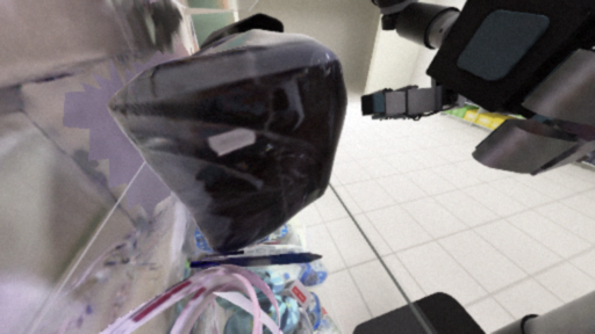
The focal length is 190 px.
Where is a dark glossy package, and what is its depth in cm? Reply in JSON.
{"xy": [256, 160], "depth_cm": 13.3}
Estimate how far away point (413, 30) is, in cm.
29.2
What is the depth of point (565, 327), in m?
0.398
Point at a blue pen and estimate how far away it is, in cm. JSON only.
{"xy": [238, 262], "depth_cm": 17.9}
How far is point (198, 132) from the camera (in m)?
0.101
